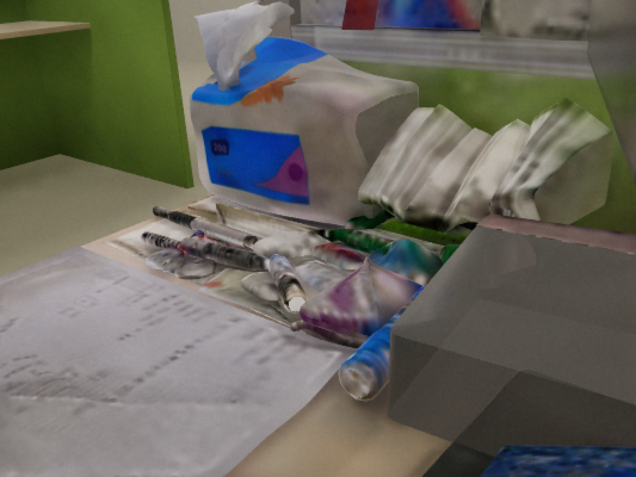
Please determine how far apart the white tissues at (444, 181) and the grey box at (508, 355) are. Measure in inches. No need to be exact. Answer: 8 inches
Looking at this photo, what's the depth of the tissue box at (279, 119) in inches? No need to be exact. Answer: 20 inches
Which of the grey box at (508, 355) or the white tissues at (444, 181) is the shorter distance from the camera? Answer: the grey box
Pixel (292, 93) is how far from the camera in inches? No need to be exact. Answer: 20 inches
